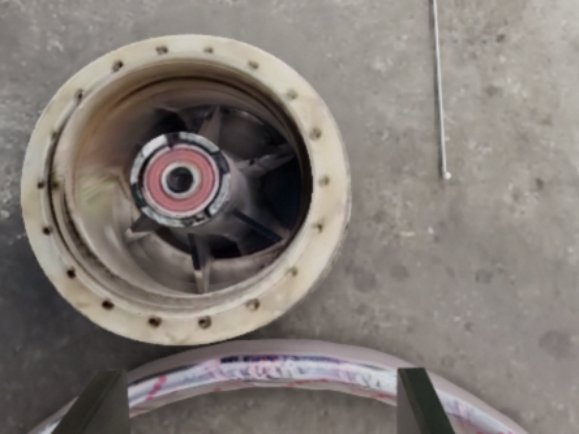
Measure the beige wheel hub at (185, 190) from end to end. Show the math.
True size ≈ 16.4 cm
Edges: (19, 190), (350, 190)
Size in the image = 350 − 19 = 331 px
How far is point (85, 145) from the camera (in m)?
0.308
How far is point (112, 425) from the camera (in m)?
0.139
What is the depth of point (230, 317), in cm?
28.8
